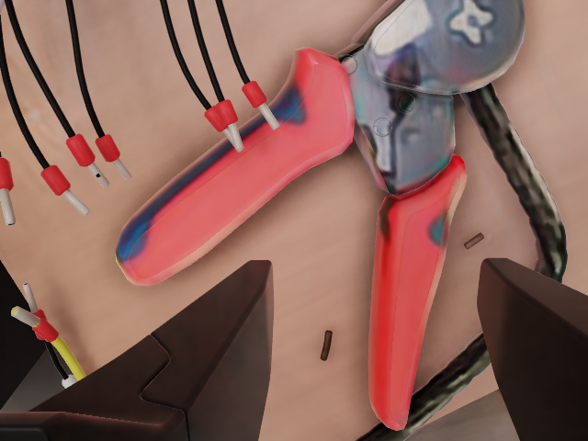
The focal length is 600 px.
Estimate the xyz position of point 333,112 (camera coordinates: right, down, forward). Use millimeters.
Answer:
(14, -38, 210)

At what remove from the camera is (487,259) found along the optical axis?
4.04 inches

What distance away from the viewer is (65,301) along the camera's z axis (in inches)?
9.42

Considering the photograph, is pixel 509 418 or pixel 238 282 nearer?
pixel 238 282

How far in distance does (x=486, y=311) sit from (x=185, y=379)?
2.34 inches

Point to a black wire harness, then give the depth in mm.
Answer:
[545, 205], 234 mm

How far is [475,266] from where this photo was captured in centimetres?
25.1

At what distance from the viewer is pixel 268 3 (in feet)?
0.727

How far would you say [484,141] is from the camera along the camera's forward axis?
0.763ft

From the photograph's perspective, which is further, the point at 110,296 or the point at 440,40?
the point at 110,296

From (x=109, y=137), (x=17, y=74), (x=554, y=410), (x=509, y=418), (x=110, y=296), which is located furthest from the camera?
(x=509, y=418)

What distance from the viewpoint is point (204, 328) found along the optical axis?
0.248 feet

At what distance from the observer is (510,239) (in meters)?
0.250

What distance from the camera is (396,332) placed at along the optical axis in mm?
232

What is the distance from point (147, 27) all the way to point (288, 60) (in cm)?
5.3

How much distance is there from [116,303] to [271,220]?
0.071 m

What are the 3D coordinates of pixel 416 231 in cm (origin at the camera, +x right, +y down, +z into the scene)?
(4.6, 0.4, 22.4)

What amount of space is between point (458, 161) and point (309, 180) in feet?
0.189
